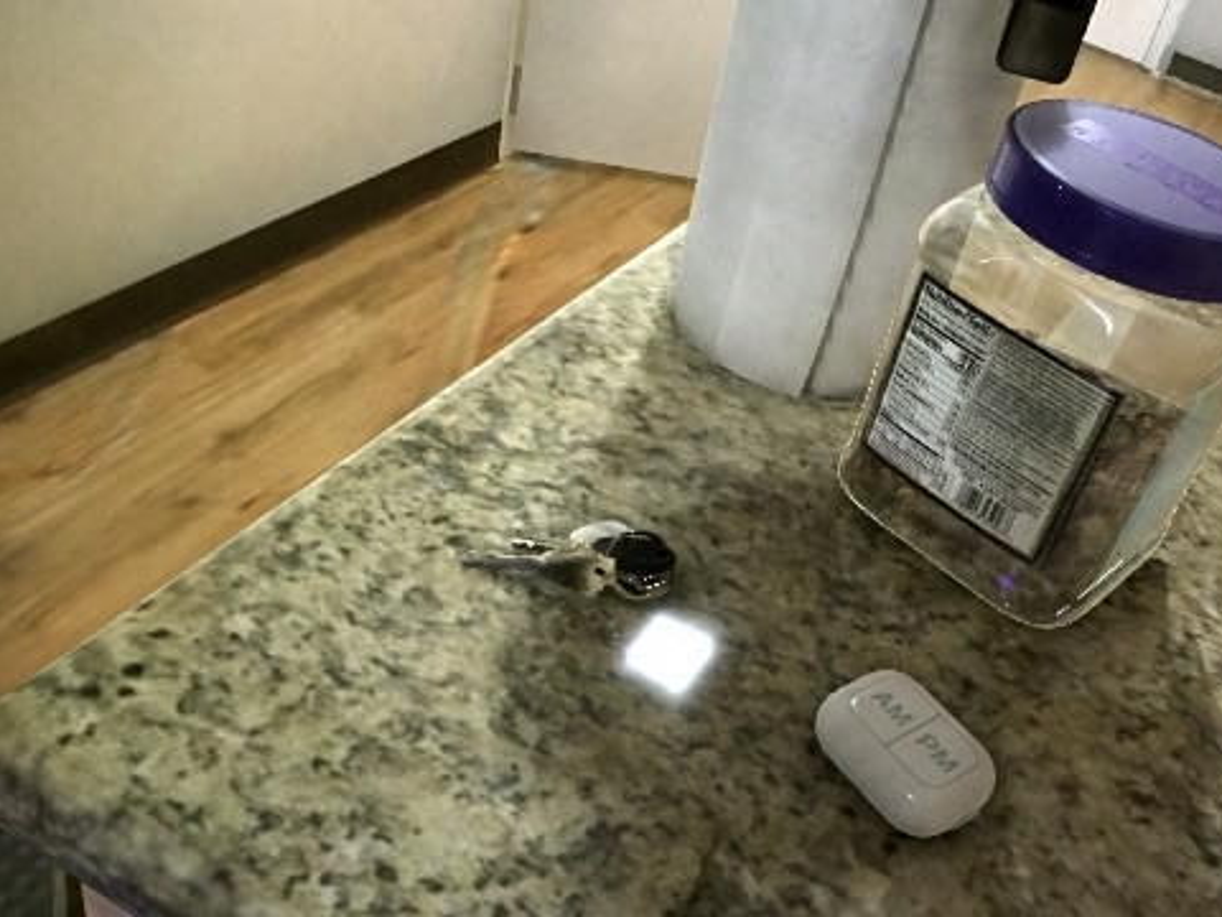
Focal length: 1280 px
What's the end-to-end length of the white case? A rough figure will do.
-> 2 inches
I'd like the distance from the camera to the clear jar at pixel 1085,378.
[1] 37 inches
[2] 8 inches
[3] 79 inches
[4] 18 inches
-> 4
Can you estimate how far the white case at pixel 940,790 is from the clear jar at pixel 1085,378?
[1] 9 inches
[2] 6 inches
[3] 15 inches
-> 2
